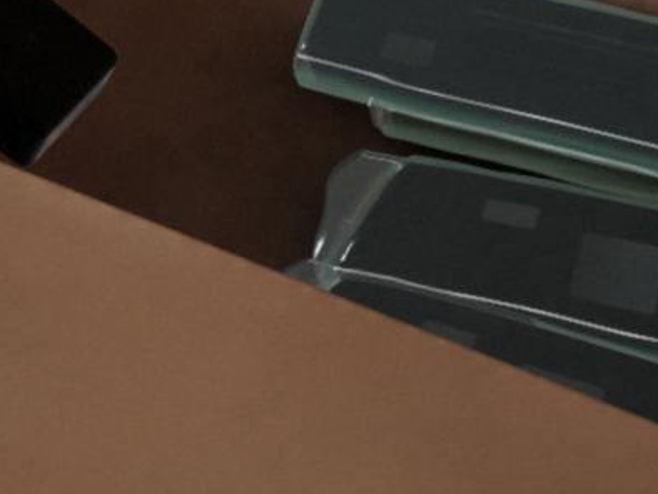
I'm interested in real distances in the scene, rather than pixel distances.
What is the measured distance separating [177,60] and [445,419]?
425 millimetres

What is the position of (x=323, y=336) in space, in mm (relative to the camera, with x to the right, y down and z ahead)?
(-1, 13, 226)

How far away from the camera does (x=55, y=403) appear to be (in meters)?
0.219

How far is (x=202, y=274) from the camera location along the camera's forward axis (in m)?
0.234

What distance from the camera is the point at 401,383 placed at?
221 mm

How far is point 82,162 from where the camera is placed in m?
0.608

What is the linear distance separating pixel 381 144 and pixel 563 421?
1.257 feet

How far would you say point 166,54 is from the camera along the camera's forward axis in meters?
0.624

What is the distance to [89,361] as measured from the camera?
22.3cm

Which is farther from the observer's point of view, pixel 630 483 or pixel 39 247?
pixel 39 247

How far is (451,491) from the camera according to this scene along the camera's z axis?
0.687 ft

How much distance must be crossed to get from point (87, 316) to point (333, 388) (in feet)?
0.129

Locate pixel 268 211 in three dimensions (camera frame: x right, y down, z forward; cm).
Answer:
(-2.4, -1.4, 58.8)

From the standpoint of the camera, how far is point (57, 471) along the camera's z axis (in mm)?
212

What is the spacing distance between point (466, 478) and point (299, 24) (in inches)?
16.95

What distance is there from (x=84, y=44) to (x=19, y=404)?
23.8 centimetres

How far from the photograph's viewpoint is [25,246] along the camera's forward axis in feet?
0.778

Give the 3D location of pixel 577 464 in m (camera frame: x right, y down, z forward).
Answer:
(0.035, 0.031, 0.212)

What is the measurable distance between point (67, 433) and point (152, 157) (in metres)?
0.396
